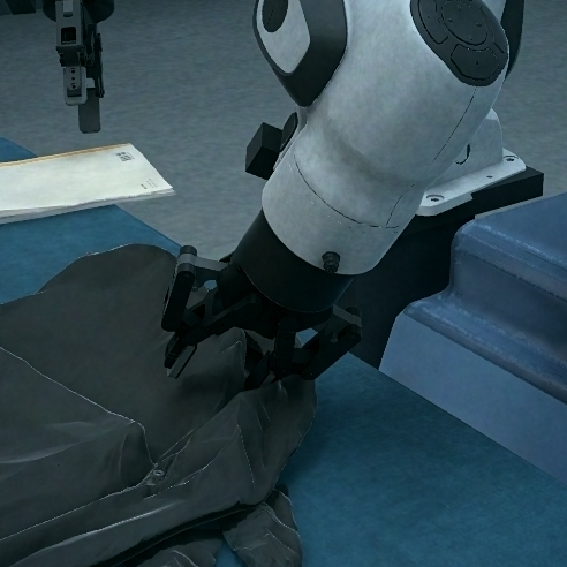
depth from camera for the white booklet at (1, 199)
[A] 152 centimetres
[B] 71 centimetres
A
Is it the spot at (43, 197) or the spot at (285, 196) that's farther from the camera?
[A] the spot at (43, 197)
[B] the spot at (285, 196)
A
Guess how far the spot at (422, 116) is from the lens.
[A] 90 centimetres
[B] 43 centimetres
A
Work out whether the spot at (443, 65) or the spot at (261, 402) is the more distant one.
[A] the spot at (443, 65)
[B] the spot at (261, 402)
B
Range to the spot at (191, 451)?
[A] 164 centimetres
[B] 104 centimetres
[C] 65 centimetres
B
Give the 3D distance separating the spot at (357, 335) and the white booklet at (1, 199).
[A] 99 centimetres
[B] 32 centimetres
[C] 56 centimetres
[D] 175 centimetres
C
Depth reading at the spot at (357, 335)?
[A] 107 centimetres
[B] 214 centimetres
A
